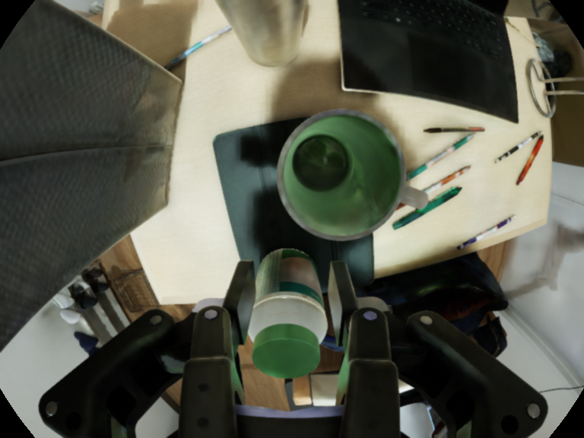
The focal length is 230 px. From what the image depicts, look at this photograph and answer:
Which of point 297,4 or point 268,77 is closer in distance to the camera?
point 297,4

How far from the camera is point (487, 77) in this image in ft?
0.756

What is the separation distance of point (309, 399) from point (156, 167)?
1.416ft

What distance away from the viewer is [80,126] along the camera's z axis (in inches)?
4.26

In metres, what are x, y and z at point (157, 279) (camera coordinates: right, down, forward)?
(-0.235, 0.106, 0.352)

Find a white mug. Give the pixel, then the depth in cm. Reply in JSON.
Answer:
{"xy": [360, 169], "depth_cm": 22.6}

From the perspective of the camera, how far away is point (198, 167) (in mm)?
297

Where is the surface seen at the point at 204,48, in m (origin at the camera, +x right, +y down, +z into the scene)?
(-0.120, -0.236, 0.245)

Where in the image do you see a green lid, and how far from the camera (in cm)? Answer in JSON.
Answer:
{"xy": [291, 346], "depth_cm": 16.9}

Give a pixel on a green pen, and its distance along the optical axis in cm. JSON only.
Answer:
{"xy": [455, 192], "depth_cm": 29.5}

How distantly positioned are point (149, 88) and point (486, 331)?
0.636 meters

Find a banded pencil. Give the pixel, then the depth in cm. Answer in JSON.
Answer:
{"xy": [207, 39], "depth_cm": 23.4}

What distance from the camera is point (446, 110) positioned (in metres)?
0.269

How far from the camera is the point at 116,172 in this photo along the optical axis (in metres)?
0.170

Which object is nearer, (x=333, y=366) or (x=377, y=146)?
(x=377, y=146)

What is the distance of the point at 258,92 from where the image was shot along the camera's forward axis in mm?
268

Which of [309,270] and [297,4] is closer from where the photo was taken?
[297,4]

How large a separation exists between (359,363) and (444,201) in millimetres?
337

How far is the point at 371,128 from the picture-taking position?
14.3 centimetres

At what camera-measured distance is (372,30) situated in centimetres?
22.4

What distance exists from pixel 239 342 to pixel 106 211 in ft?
0.588
